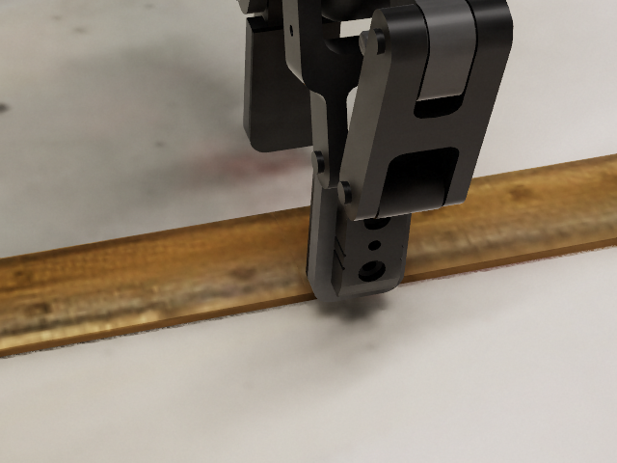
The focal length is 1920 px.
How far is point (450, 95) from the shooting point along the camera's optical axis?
14.52 inches

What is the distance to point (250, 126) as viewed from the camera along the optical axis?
47.9 cm

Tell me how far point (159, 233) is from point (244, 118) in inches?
1.54

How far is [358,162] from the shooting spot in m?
0.386

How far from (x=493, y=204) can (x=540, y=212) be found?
12 mm

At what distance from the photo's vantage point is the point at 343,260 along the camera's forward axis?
0.428 meters

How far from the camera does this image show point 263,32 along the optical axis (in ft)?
1.510

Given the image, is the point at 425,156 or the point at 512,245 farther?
the point at 512,245

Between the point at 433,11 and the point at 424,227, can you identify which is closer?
the point at 433,11

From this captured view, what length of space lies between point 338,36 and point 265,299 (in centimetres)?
6.8

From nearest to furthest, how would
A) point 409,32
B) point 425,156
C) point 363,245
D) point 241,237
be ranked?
point 409,32, point 425,156, point 363,245, point 241,237

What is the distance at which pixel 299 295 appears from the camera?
45.3cm

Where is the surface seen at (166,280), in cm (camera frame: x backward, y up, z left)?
(-45.3, -1.1, 3.4)

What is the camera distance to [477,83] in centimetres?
36.7

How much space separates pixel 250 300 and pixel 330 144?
59 mm

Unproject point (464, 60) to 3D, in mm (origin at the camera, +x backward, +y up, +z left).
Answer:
(-360, 32, -29)

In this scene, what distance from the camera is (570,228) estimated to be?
1.550 feet

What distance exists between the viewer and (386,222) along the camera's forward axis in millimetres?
425

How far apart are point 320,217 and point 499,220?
0.210ft

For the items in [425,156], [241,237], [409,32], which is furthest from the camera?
[241,237]

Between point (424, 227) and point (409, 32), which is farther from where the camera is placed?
point (424, 227)

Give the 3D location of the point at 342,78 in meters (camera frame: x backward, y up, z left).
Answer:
(-0.402, 0.032, -0.007)
